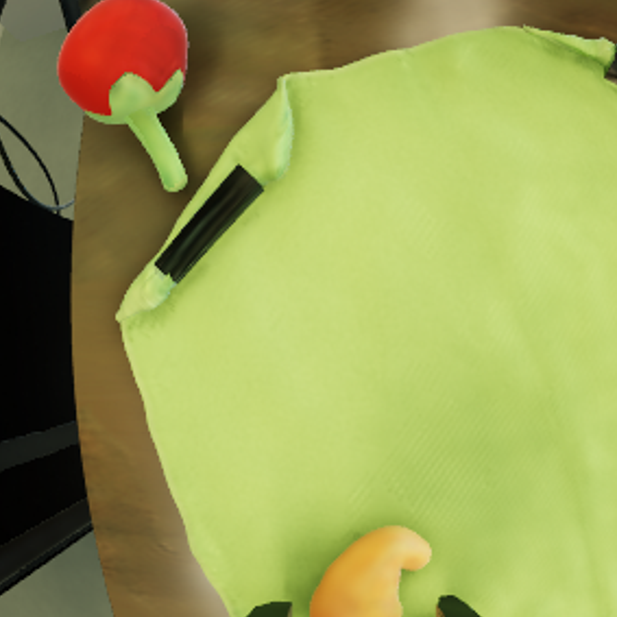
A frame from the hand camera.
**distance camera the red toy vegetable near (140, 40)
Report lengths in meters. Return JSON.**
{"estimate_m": 0.150}

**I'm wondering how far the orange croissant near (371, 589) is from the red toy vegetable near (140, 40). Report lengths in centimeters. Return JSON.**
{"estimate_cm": 20.7}

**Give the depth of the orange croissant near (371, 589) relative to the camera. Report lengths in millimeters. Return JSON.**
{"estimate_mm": 151}

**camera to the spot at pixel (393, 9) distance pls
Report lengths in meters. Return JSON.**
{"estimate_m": 0.189}

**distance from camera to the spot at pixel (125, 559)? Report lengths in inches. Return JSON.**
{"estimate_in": 7.2}

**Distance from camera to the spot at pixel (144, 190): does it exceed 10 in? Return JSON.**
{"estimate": false}

